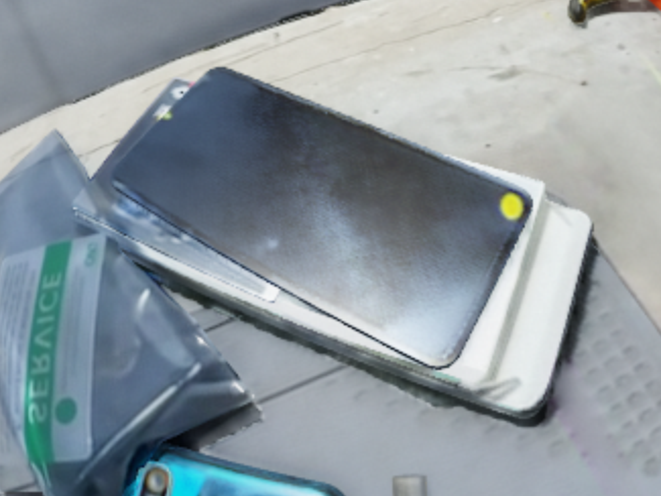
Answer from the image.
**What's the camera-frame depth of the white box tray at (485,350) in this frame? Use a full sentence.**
The range from the camera to the white box tray at (485,350) is 17.0 cm.

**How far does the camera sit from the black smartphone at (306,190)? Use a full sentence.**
From the viewpoint of this photo, the black smartphone at (306,190) is 20.3 cm away.

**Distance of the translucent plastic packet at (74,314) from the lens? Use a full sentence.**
Along the camera's viewing axis, the translucent plastic packet at (74,314) is 19.4 cm out.

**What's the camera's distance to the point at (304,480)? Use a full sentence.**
Looking through the camera, the point at (304,480) is about 17.0 cm away.

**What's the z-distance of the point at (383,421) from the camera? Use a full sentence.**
Measured from the camera, the point at (383,421) is 18.3 cm away.

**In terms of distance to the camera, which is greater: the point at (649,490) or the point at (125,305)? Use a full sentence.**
Of the two, the point at (649,490) and the point at (125,305), the farther is the point at (125,305).

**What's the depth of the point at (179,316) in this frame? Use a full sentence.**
Along the camera's viewing axis, the point at (179,316) is 18.9 cm out.

